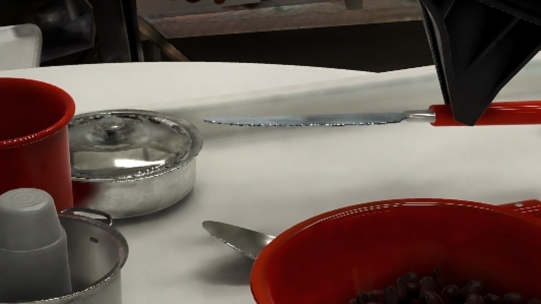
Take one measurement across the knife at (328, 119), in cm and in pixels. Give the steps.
Actual span: about 13.0 cm
Edges: (218, 124), (453, 115)
Apparent span = sqrt((453 - 218)^2 + (124 - 115)^2) = 235 px
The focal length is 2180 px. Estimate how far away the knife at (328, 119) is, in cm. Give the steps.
Depth = focal length * actual span / apparent span = 2180 * 13.0 / 235 = 120.6 cm
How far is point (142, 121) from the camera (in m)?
1.245
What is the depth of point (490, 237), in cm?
108.0
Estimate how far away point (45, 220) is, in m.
1.055
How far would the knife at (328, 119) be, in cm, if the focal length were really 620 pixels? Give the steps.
Depth = focal length * actual span / apparent span = 620 * 13.0 / 235 = 34.3 cm
